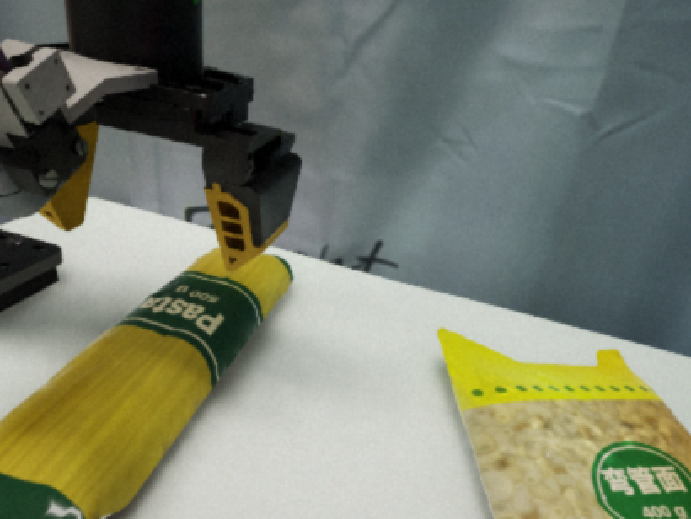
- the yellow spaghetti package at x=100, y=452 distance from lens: 24 cm
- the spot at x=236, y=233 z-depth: 26 cm
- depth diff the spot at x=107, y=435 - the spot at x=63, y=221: -5 cm
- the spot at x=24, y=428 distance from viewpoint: 25 cm
